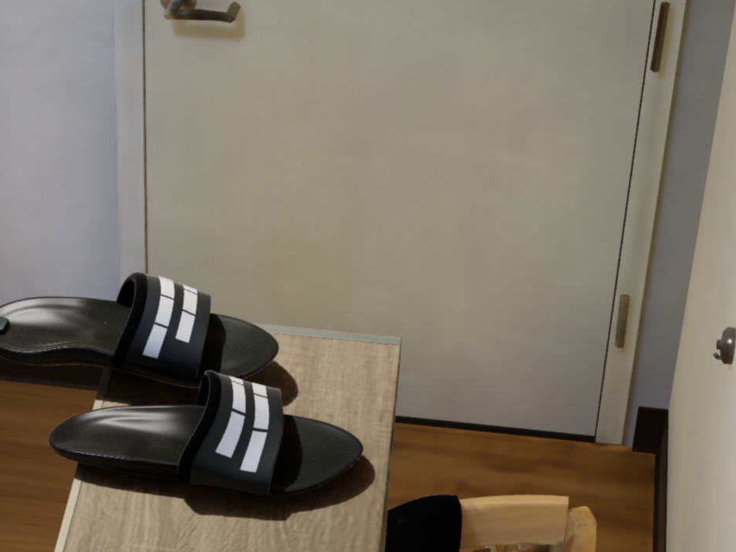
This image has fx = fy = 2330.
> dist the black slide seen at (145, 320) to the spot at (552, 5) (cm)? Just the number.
178
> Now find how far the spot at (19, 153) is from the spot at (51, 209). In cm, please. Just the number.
13
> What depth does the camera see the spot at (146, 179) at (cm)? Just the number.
421
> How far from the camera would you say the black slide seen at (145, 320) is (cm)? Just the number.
228
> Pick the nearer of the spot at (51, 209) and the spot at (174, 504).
spot at (174, 504)
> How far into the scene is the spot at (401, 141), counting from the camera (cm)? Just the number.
409
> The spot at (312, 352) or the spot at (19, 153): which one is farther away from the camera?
spot at (19, 153)
